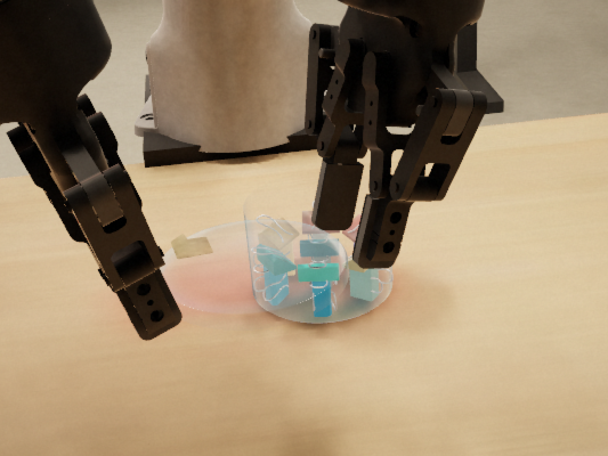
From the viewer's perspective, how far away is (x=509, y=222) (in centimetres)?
75.0

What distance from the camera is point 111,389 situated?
598 millimetres

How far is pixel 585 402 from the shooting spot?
0.56 metres

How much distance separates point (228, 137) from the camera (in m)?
0.87

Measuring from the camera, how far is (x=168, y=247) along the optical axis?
0.75 m

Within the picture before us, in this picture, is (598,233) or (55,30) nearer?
(55,30)

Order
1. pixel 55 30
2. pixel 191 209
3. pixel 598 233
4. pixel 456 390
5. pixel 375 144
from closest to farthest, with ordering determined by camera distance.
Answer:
pixel 55 30 → pixel 375 144 → pixel 456 390 → pixel 598 233 → pixel 191 209

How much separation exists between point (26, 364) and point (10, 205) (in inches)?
9.26

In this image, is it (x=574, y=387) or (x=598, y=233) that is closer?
(x=574, y=387)

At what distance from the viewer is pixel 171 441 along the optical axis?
1.812 ft

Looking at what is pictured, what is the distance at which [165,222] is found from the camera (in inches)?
30.86

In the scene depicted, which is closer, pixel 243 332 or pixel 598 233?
pixel 243 332

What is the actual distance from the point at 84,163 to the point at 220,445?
202 mm

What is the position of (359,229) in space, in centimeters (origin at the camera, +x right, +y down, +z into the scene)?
(2.8, 0.1, 51.3)

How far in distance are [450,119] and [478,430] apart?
18.0 cm

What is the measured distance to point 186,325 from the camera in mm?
654

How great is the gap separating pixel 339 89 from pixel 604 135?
0.43m

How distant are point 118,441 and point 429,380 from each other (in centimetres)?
17.6

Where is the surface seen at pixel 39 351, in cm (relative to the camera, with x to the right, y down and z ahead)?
(-16.3, 7.6, 63.7)

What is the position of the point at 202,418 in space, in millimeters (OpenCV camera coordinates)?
(-56, 105, 568)

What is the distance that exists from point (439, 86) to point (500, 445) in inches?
7.58

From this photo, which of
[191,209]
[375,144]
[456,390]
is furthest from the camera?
[191,209]

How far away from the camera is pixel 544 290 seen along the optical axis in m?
0.67
